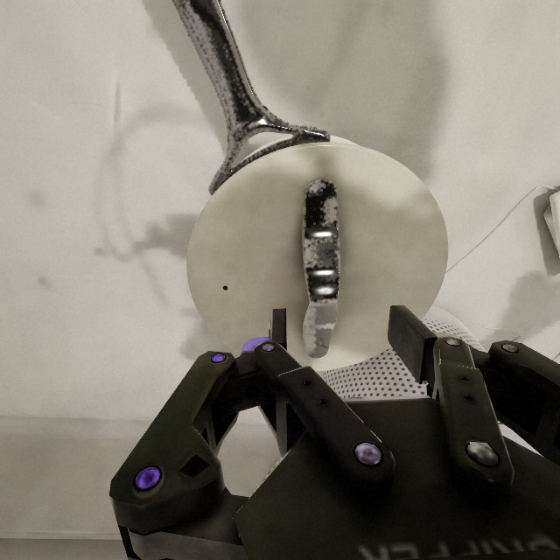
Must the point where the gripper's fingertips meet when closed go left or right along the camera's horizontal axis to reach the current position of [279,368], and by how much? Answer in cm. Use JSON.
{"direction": "left", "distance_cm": 3.1}

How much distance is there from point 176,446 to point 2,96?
0.358m

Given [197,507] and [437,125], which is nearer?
[197,507]

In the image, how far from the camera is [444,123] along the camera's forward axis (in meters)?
0.291

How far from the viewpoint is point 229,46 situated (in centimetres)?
17.4

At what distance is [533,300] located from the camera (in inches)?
15.77

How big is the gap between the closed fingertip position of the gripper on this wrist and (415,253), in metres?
0.102

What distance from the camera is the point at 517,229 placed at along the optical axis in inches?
13.72

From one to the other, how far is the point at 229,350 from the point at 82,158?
28.3 centimetres

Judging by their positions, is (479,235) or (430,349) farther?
(479,235)

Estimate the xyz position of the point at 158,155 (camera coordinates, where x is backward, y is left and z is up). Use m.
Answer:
(-0.300, 0.118, 0.121)

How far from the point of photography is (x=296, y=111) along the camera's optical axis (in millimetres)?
283

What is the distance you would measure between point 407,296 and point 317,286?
0.285ft

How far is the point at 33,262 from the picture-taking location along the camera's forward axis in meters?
0.357

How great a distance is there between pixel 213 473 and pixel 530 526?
65 mm

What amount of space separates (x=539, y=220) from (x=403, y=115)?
202 millimetres

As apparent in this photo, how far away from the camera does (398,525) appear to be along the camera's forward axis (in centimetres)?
6.1

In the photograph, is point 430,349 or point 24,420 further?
point 24,420

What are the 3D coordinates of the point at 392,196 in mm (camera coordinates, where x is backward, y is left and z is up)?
(-208, -76, 56)

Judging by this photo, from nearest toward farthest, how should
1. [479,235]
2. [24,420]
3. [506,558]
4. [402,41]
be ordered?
[506,558], [402,41], [479,235], [24,420]

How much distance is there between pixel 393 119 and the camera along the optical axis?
288 mm

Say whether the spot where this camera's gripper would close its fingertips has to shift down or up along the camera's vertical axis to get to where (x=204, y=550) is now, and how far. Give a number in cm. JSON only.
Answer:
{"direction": "down", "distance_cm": 3.7}

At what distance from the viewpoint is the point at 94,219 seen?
33.2 cm

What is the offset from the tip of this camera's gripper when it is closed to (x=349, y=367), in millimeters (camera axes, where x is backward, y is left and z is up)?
(-173, -46, -76)

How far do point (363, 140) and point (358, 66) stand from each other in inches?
2.38

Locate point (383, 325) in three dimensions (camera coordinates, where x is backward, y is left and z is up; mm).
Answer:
(-266, -89, -39)

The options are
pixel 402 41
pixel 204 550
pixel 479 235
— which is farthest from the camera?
pixel 479 235
